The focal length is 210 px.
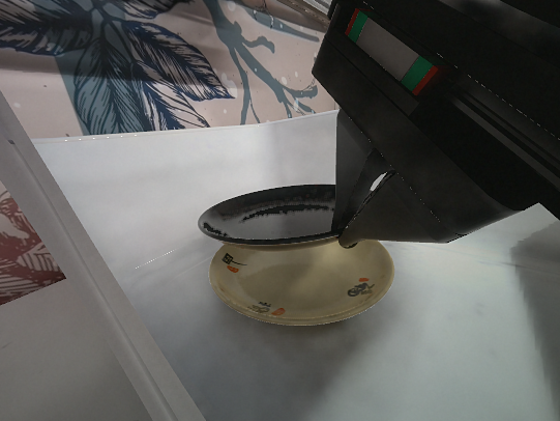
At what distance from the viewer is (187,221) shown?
0.26m

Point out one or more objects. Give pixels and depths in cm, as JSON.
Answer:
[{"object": "black plate", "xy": [280, 227], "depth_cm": 17.5}]

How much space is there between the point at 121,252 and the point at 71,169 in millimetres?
87

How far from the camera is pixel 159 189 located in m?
0.22

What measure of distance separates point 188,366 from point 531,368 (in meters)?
0.17

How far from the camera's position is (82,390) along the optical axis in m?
0.11

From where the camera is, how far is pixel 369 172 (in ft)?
0.25

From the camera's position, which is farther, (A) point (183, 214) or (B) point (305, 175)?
(B) point (305, 175)

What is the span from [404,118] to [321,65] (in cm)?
3.5

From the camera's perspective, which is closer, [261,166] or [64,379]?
[64,379]

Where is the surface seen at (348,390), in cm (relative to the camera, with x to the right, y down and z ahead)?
(3.1, 8.6, 10.6)

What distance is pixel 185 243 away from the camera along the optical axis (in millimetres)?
254

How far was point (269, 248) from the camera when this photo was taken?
12.2cm

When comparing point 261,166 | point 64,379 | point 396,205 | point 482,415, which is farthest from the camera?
point 261,166

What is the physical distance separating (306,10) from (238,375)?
0.67 metres

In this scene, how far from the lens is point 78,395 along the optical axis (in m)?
0.11

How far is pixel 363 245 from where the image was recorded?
0.21 meters

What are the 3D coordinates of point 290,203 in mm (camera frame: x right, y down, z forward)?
(9, -8, 239)
